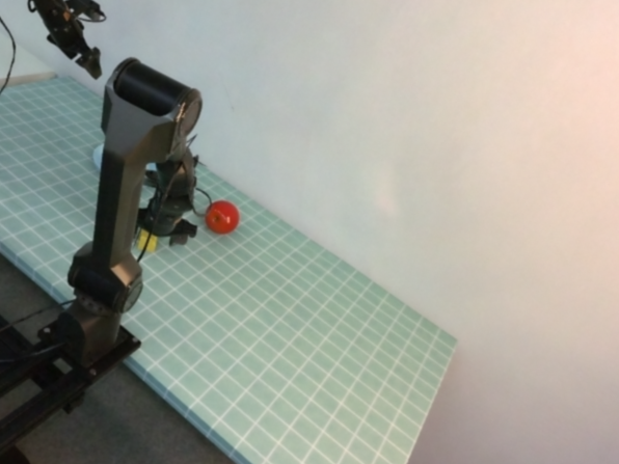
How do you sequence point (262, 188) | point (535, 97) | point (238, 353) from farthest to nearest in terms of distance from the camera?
point (262, 188) > point (535, 97) > point (238, 353)

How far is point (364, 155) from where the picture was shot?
113.6 centimetres

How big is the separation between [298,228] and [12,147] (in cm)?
70.8

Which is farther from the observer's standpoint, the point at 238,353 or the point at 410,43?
the point at 410,43

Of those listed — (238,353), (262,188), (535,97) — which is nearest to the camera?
(238,353)

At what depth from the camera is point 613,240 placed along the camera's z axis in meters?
1.001

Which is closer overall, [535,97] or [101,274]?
[101,274]

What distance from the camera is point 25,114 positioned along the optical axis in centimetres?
117.2

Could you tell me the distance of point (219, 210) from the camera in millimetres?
1085

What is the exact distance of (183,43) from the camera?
48.15 inches

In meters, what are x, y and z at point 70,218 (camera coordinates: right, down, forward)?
(-0.495, -0.028, 0.958)

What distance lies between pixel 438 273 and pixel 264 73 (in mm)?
608

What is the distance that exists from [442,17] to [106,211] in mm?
731

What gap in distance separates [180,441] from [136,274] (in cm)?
102.5

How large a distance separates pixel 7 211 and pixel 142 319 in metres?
0.360

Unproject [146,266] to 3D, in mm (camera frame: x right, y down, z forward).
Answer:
(-328, 69, 948)

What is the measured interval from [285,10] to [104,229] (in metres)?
0.714

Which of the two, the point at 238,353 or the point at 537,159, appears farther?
the point at 537,159

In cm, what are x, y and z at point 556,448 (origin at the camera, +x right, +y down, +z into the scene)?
(55.2, 49.9, 119.8)

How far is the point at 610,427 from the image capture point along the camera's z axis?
44.42 inches

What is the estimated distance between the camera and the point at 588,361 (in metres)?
1.098

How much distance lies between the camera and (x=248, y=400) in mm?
811

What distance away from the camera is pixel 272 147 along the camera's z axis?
122.4cm
